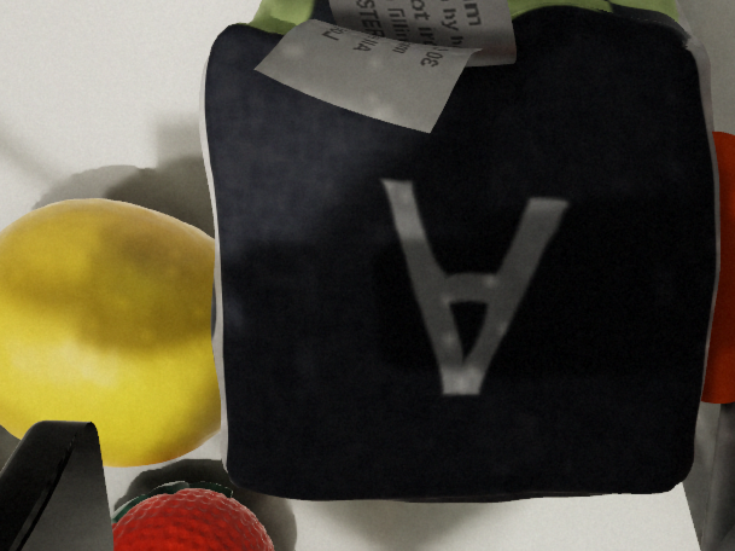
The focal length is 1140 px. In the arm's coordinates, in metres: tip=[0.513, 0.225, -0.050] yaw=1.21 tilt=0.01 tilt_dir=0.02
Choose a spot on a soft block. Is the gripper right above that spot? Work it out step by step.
Soft block: at (514, 156)
Going straight down, the gripper lands at: (467, 310)
Error right in the image ≈ 0.007 m
Error up in the image ≈ 0.024 m
Image right, in the arm's axes = (cos(yaw), sin(yaw)) = (cos(1.21), sin(1.21)) = (0.353, 0.936)
Image up, in the arm's axes = (-sin(yaw), cos(yaw)) = (-0.936, 0.353)
Move = error right × image right + error up × image up = 0.007 × (0.353, 0.936) + 0.024 × (-0.936, 0.353) = (-0.020, 0.015) m
Target = tip + move = (0.513, 0.225) + (-0.020, 0.015) = (0.493, 0.240) m
Distance to move = √((-0.020)² + 0.015²) = 0.025 m
Lined up (within 0.02 m)? 0.025 ≥ 0.02, so no
